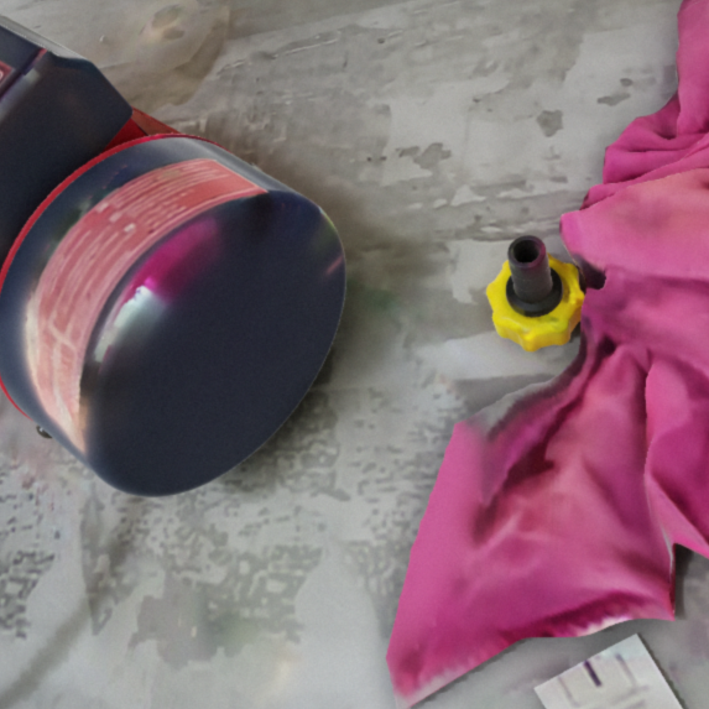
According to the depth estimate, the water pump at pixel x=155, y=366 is 23.2 centimeters from the camera.
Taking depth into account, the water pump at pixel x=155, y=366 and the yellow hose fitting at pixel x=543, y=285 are 13.7 centimeters apart.
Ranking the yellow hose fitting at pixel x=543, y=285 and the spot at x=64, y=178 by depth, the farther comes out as the yellow hose fitting at pixel x=543, y=285.
